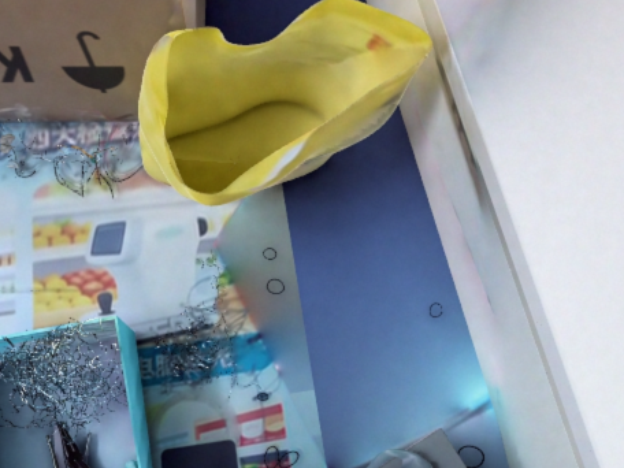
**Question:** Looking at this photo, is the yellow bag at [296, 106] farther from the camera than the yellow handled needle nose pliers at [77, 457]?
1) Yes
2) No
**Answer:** 1

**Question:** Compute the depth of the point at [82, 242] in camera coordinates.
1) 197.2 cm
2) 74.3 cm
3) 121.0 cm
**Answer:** 2

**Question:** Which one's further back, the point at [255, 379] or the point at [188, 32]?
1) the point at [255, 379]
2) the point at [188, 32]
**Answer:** 1

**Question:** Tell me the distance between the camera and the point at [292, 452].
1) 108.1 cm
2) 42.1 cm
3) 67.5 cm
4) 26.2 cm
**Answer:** 3

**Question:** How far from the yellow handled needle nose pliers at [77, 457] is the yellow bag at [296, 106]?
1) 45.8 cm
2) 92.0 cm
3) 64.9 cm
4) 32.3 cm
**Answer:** 1

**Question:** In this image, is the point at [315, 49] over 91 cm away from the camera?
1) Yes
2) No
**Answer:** 2

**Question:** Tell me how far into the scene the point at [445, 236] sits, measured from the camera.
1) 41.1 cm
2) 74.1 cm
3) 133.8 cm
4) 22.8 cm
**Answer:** 2

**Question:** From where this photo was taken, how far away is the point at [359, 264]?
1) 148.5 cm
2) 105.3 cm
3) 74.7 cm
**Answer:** 3

